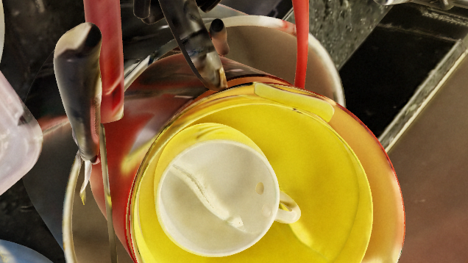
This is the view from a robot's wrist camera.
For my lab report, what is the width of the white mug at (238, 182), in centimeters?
My estimate is 8.3 cm.
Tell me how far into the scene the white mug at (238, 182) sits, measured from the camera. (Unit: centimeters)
The white mug at (238, 182) sits about 42.1 cm away.
